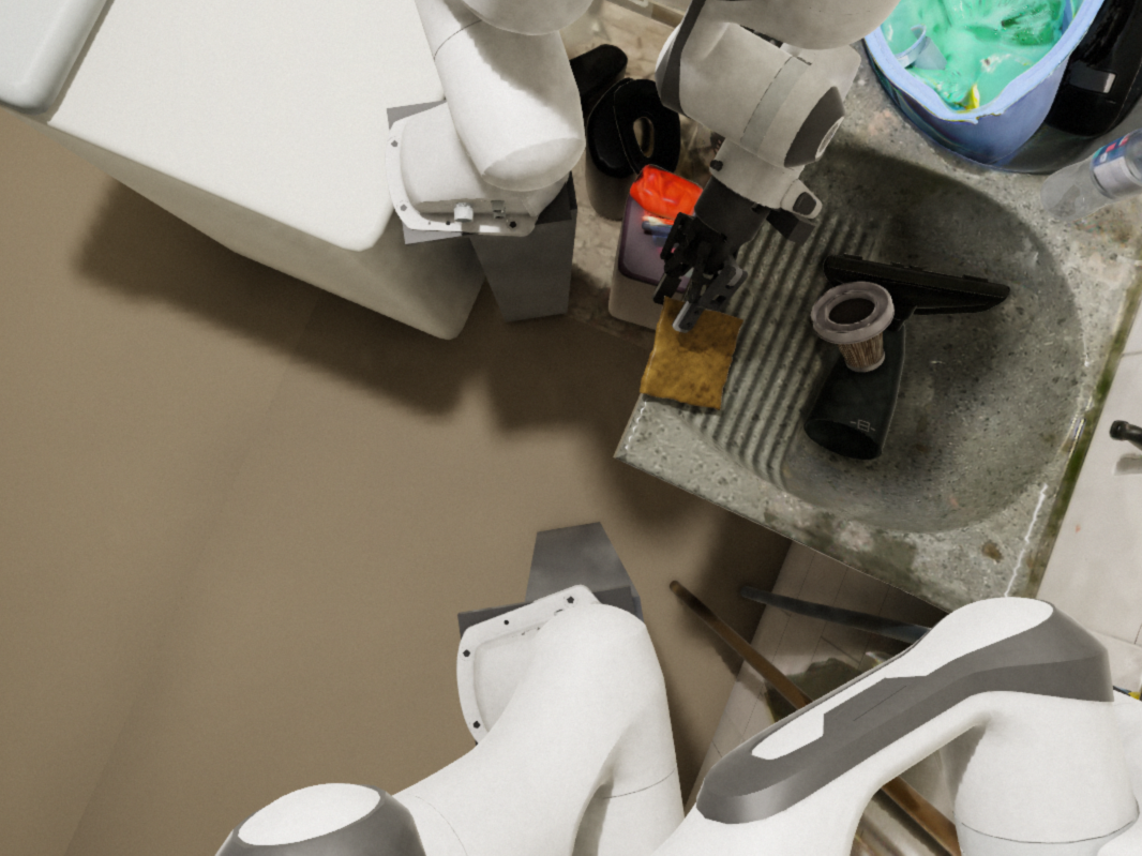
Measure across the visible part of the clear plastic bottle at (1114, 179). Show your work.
Physical size ≈ 6.4 cm
Edge pixels: (1099, 149), (1125, 200)
Size in pixels = √((1125 − 1099)² + (200 − 149)²) = 57 px
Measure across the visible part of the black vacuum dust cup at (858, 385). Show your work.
Physical size ≈ 9.4 cm
Edge pixels: (827, 376), (897, 397)
Size in pixels = √((897 − 827)² + (397 − 376)²) = 73 px
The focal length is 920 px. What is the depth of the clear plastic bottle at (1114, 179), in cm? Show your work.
Depth = focal length × physical size ÷ size in pixels = 920 × 6.4 ÷ 57 = 103.3 cm
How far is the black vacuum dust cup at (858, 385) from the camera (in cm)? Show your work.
Depth = focal length × physical size ÷ size in pixels = 920 × 9.4 ÷ 73 = 118.5 cm
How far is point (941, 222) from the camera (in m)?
1.23
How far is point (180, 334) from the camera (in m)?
2.05
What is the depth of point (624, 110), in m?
1.79
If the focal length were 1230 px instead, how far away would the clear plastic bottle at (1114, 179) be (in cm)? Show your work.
Depth = focal length × physical size ÷ size in pixels = 1230 × 6.4 ÷ 57 = 138.1 cm
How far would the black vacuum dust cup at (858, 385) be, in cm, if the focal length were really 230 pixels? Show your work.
Depth = focal length × physical size ÷ size in pixels = 230 × 9.4 ÷ 73 = 29.6 cm
